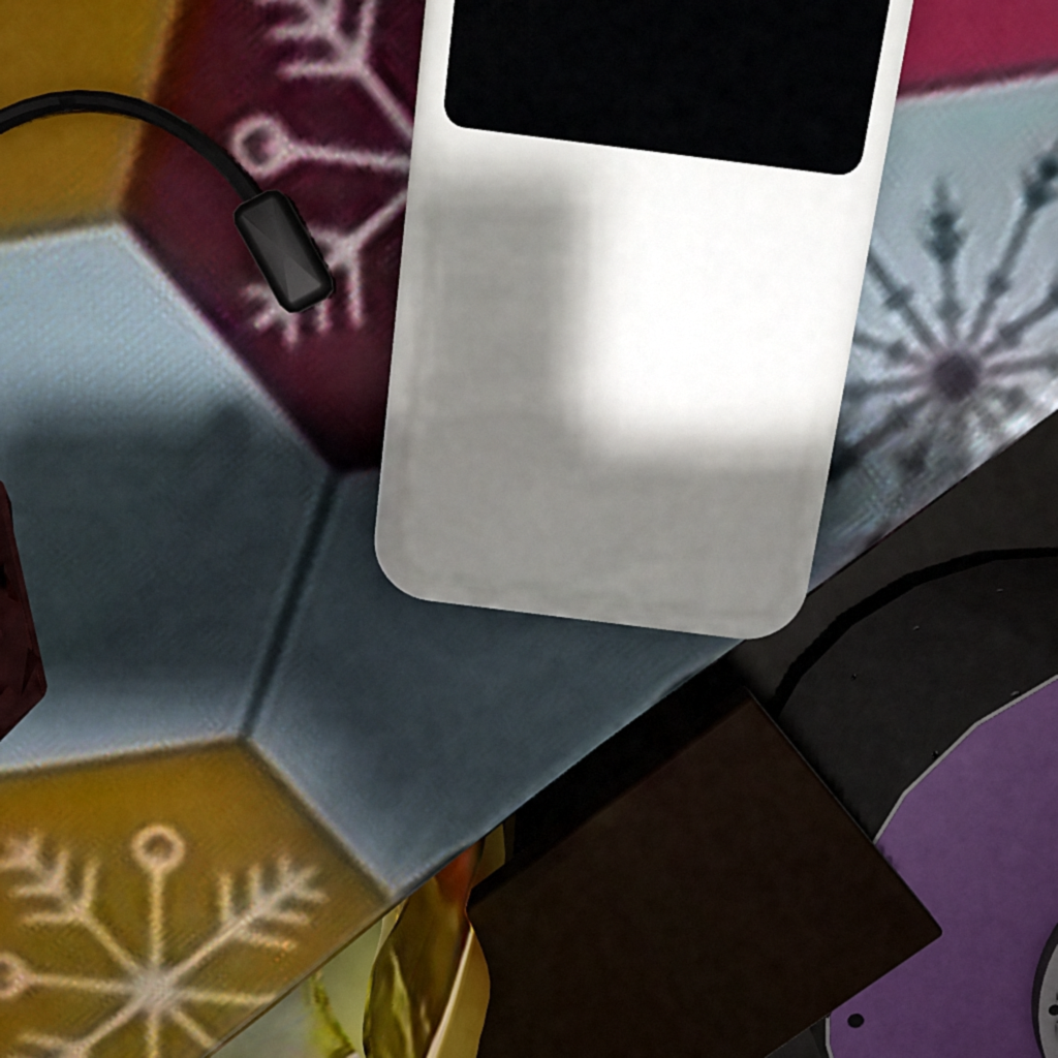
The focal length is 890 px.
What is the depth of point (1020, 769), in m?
0.628
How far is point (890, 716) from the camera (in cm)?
71.0
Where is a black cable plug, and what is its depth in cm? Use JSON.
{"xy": [296, 293], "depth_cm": 15.1}
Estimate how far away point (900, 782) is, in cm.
64.2
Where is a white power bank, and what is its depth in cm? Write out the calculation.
Location: (556, 474)
Endpoints: (400, 278), (855, 322)
Apparent span = √((855 - 400)² + (322 - 278)²) = 457 px
Physical span ≈ 6.6 cm
Distance = focal length × physical span / apparent span = 890 × 6.6 / 457 = 12.9 cm
